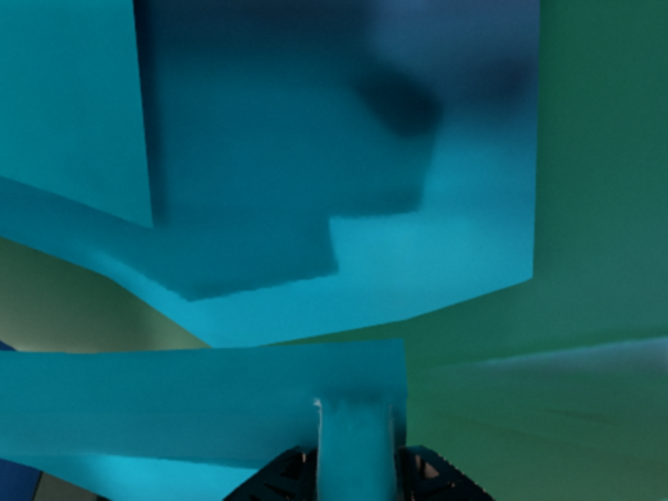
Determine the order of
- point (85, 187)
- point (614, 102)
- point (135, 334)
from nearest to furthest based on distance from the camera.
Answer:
point (614, 102)
point (85, 187)
point (135, 334)

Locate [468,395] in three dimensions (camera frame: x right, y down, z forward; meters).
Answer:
(0.036, 0.039, 0.217)

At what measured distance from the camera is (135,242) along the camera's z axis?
0.168 meters

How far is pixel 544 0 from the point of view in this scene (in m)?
0.109

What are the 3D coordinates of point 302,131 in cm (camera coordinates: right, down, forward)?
(-0.5, -1.9, 13.3)

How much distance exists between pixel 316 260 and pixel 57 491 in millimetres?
487

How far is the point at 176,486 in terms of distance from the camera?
0.421 feet

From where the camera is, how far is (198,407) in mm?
101

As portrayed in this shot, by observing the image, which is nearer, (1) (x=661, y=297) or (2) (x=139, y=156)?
(2) (x=139, y=156)

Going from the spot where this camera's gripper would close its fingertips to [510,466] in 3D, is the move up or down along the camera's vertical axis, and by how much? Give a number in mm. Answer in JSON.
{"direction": "down", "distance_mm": 39}

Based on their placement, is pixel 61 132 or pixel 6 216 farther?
pixel 6 216

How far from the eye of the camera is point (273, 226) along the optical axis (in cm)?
15.7

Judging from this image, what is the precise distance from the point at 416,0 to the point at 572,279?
78 mm

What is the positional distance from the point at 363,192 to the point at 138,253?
0.054 m

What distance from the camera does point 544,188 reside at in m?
0.142

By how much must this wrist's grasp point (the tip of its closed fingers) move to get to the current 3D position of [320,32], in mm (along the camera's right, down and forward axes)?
(-6, -60, 0)

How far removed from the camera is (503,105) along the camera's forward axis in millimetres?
123

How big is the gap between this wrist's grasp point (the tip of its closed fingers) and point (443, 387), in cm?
10.3

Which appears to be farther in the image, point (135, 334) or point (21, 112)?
point (135, 334)

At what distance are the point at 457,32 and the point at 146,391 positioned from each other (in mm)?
63

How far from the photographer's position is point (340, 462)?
94 mm

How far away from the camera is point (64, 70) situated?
0.124 meters

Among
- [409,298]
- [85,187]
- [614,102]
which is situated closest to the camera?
[614,102]

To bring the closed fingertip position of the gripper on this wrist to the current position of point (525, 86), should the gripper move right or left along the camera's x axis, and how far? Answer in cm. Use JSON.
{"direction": "right", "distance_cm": 2.5}

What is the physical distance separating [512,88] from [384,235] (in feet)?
0.145

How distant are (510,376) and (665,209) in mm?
75

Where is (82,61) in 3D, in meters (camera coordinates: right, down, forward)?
(-0.037, -0.028, 0.122)
